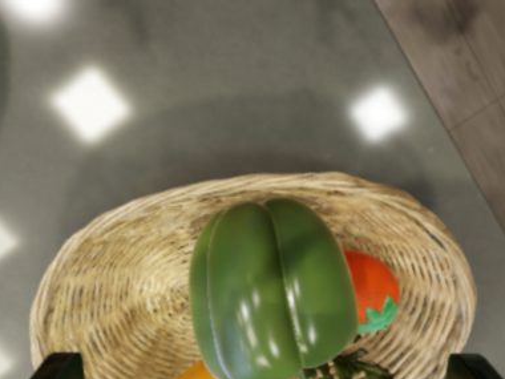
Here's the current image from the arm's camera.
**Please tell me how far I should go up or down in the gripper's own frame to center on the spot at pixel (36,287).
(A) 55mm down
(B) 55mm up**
(A) 55mm down

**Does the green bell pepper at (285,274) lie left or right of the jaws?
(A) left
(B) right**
(B) right

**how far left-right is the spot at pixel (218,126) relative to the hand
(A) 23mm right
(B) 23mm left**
(B) 23mm left

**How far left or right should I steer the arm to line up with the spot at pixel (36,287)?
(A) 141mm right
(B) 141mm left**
(B) 141mm left

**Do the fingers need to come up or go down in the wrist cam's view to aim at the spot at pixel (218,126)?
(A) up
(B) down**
(A) up

